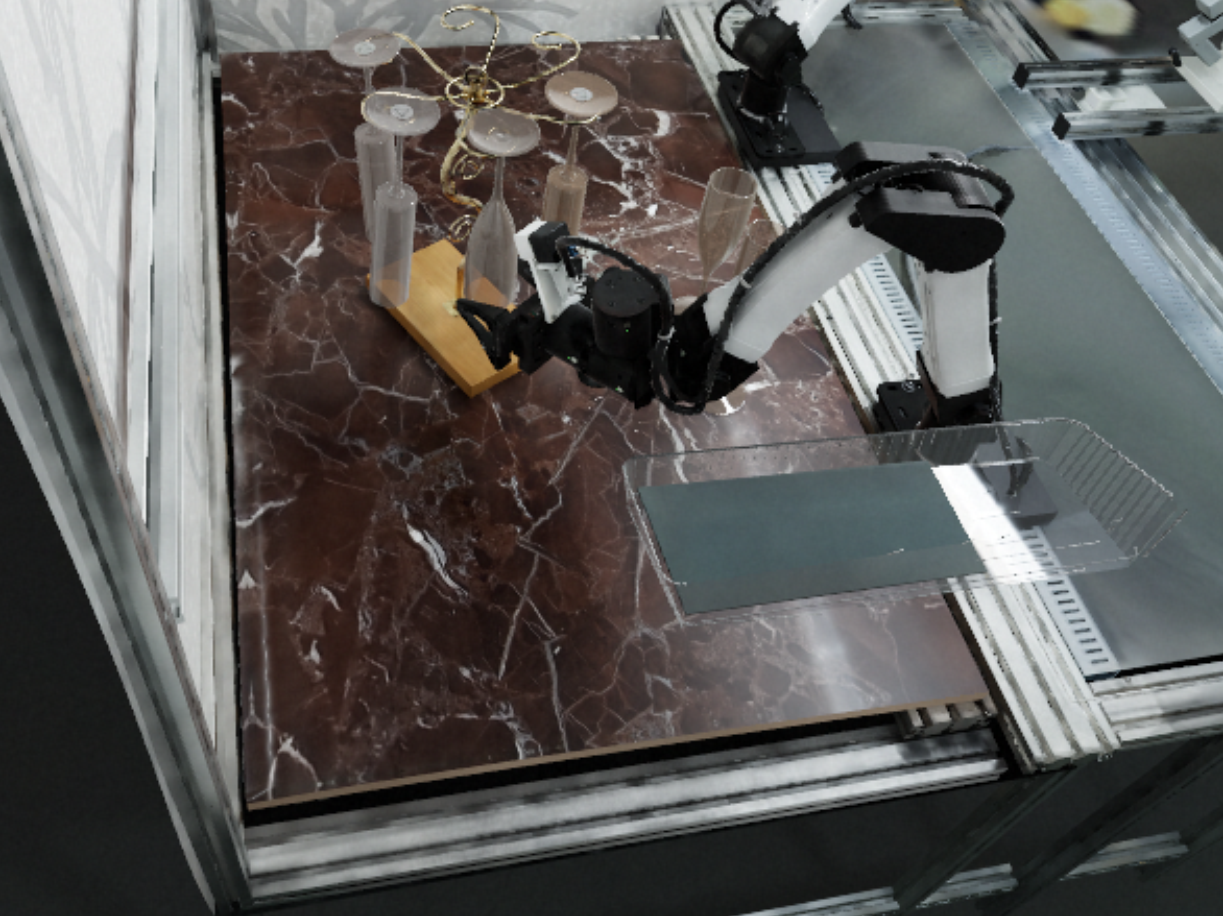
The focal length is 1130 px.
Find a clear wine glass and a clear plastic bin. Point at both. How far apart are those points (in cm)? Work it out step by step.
Clear wine glass: pixel (483, 261), depth ~ 111.5 cm
Clear plastic bin: pixel (1063, 508), depth ~ 81.9 cm
Gap in the image plane ~ 47.7 cm
Depth gap = 111.5 - 81.9 = 29.6 cm
Distance = sqrt(gap in the image plane**2 + depth gap**2) = sqrt(47.7**2 + 29.6**2) = 56.1 cm
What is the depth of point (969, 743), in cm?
109.4
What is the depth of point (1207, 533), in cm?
123.5
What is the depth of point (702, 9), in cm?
183.9
